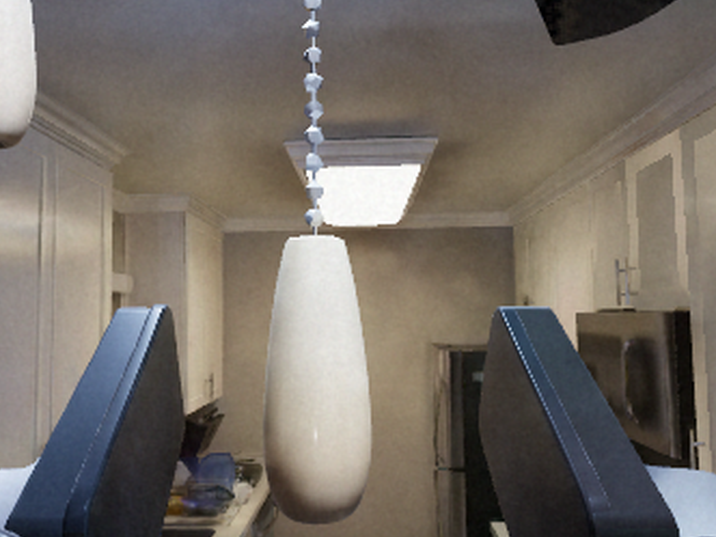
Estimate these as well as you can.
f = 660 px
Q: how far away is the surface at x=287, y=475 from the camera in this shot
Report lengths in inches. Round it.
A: 4 inches.
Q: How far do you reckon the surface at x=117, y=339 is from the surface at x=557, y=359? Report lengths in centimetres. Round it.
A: 5 centimetres.
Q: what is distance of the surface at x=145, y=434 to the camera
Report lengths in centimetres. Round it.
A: 7 centimetres.
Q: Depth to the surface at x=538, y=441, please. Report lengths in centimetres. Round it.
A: 7 centimetres.
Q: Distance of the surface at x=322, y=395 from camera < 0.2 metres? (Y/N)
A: Y.
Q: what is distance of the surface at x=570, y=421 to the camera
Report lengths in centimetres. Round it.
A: 7 centimetres.
